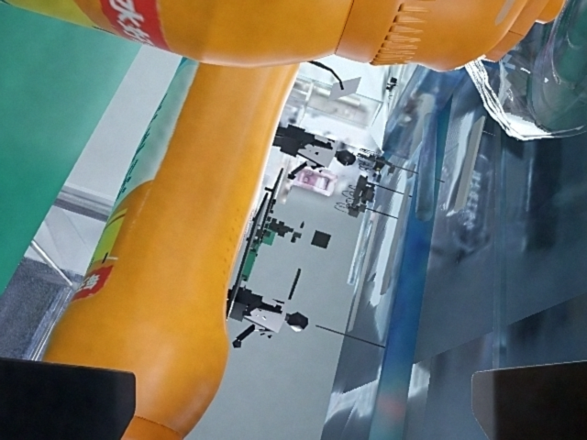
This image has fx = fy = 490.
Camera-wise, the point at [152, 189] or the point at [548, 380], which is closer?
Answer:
point at [548, 380]
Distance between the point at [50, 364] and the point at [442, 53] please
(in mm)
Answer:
92
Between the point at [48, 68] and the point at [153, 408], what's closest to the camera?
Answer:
point at [153, 408]
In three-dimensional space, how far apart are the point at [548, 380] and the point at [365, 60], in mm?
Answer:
72
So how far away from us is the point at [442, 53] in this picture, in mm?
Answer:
93
